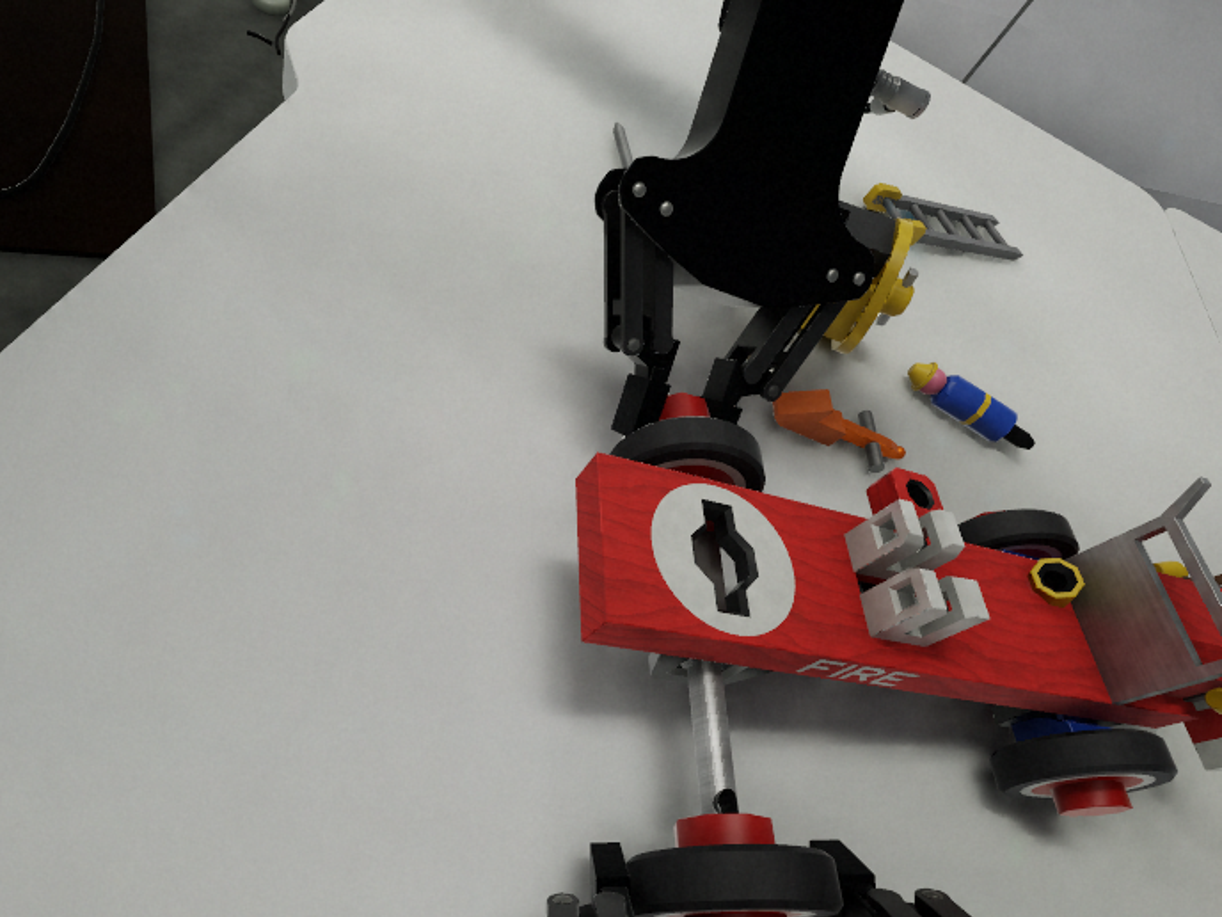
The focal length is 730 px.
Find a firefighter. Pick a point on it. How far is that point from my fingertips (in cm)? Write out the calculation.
Where the fingertips would meet: pixel (717, 881), depth ≈ 18.0 cm
Firefighter: pixel (967, 404), depth ≈ 34.2 cm
Ahead = object depth - fingertip depth = 34.2 - 18.0 = 16.2 cm
Right of the fingertips ≈ 15.5 cm
Down from the fingertips ≈ -14.1 cm
Distance = √(ahead² + right² + down²) = √(16.2² + 15.5² + (-14.1)²) = 26.5 cm
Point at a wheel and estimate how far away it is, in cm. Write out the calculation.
Location: (739, 852)
Opposite edges: (630, 890), (836, 872)
Size in the image = √((836 - 630)² + (890 - 872)²) = 207 px
True size ≈ 4.4 cm
Distance from the camera = focal length · true size / size in the image = 730 · 4.4 / 207 = 15.5 cm
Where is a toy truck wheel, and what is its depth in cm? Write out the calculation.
Location: (1082, 775)
Opposite edges: (1071, 817), (1093, 720)
Size in the image = √((1093 - 1071)² + (817 - 720)²) = 99 px
True size ≈ 3.2 cm
Distance from the camera = focal length · true size / size in the image = 730 · 3.2 / 99 = 23.6 cm
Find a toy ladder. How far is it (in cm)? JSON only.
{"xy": [878, 201], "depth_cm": 42.9}
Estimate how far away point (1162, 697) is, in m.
0.24
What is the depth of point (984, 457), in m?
0.35
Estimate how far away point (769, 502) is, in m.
0.21
